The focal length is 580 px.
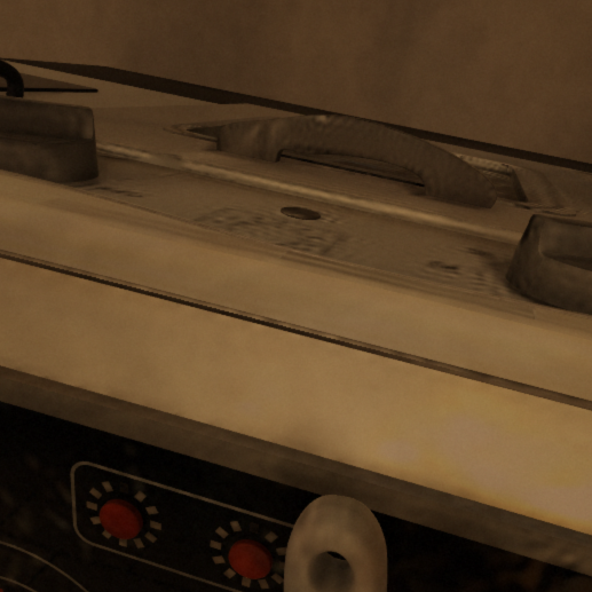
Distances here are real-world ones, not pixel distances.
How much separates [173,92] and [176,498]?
22.19 inches

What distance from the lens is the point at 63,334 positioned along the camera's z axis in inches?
5.89

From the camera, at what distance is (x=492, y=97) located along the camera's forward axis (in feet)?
2.360

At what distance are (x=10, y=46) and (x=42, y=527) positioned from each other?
890 mm

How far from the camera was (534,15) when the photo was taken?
682 millimetres

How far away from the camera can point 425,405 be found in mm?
127

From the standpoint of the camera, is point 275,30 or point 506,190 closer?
point 506,190

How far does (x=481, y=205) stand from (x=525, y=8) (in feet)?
1.805

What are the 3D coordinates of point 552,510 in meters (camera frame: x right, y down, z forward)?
(0.059, 0.049, 0.126)

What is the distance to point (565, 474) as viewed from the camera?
0.402ft

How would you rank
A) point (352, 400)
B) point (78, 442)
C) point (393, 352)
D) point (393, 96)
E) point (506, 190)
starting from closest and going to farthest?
point (393, 352) → point (352, 400) → point (78, 442) → point (506, 190) → point (393, 96)

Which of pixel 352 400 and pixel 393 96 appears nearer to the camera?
pixel 352 400

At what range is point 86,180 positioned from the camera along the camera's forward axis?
206mm

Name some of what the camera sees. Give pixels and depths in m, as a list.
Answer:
- oven door (305, 150): 0.268 m

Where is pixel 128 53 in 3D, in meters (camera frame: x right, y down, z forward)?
(-0.224, -0.326, 0.837)

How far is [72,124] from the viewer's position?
0.206 metres

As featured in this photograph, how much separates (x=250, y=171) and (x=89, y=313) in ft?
0.384

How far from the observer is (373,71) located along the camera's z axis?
29.57 inches
